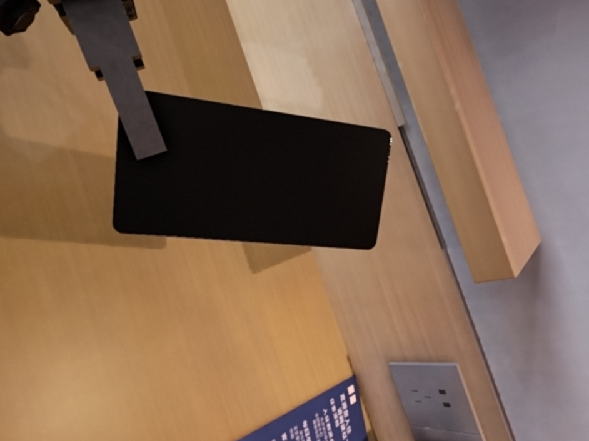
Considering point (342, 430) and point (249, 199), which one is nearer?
point (249, 199)

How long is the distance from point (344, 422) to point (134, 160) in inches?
17.78

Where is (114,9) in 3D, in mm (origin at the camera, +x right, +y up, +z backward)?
(-86, 101, -170)

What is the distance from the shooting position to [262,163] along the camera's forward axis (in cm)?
21.1

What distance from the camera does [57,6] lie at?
179mm

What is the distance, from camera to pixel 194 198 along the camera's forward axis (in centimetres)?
20.2

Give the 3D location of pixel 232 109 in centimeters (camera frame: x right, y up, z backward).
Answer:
(-3.5, 6.2, -20.2)

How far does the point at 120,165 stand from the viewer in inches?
7.36

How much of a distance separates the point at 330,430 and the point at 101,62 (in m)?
0.475

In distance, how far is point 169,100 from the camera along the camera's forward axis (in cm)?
19.1

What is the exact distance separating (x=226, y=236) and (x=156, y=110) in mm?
78

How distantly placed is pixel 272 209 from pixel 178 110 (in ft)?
0.250

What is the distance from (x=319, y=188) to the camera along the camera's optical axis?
22.5cm

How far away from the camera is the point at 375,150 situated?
0.234 metres

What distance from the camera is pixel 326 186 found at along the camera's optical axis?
8.90 inches

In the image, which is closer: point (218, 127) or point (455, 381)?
point (218, 127)

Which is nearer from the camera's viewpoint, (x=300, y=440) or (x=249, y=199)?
(x=249, y=199)
